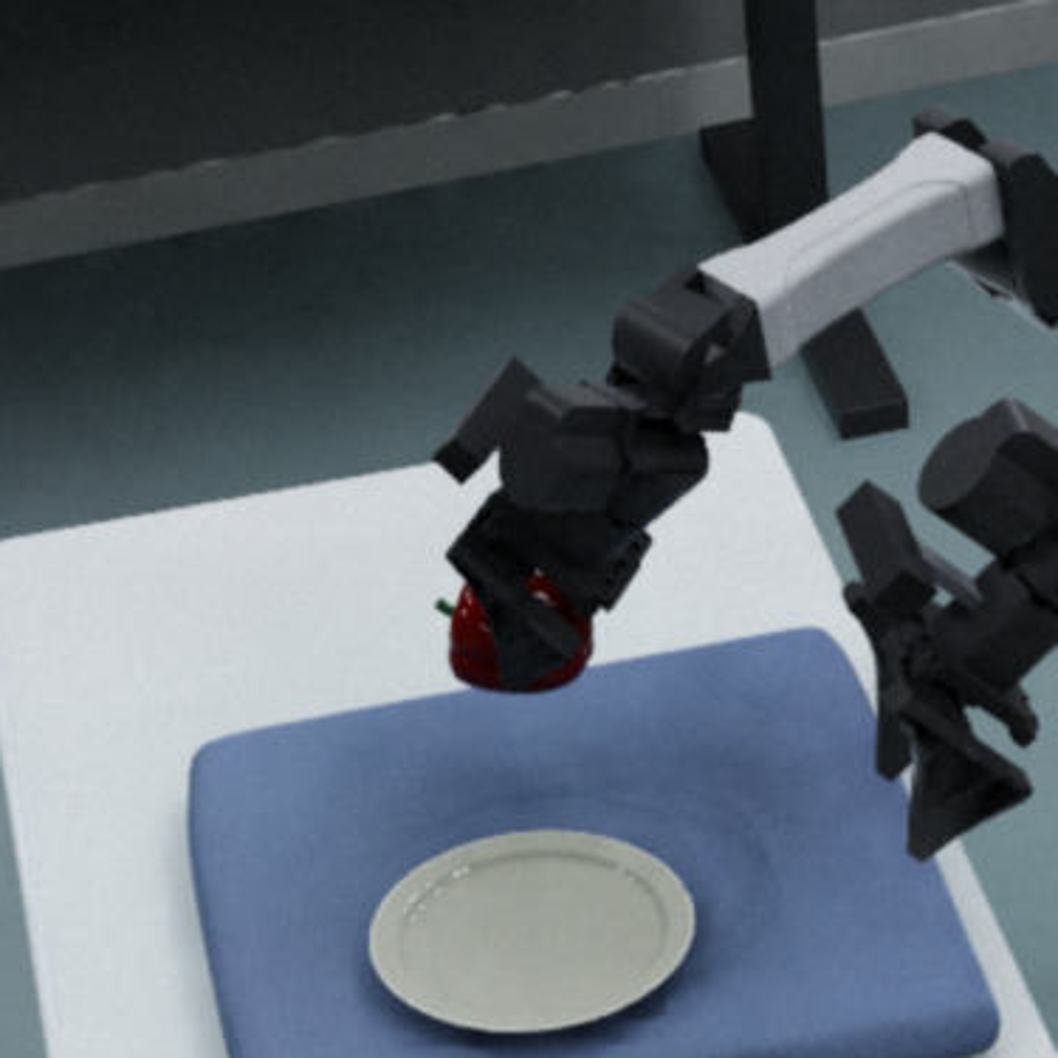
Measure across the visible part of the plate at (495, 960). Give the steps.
True size ≈ 19.5 cm
Opposite edges: (369, 932), (694, 932)
Size in pixels = 694 − 369 = 325 px
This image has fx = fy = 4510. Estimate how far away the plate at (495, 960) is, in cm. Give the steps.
Depth = focal length × true size / size in pixels = 4510 × 19.5 / 325 = 270.6 cm
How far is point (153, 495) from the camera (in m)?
4.705
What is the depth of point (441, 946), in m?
2.733
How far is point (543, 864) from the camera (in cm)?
277.8
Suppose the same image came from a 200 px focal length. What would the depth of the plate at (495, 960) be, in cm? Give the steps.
Depth = focal length × true size / size in pixels = 200 × 19.5 / 325 = 12.0 cm
